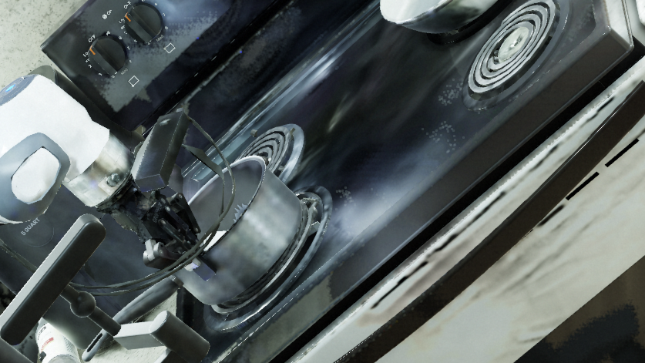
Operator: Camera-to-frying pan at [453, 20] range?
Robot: Approximately 12.7 feet.
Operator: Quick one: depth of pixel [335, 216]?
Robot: It's about 12.7 feet away.
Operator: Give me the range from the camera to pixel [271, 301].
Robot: It's roughly 12.6 feet from the lens.
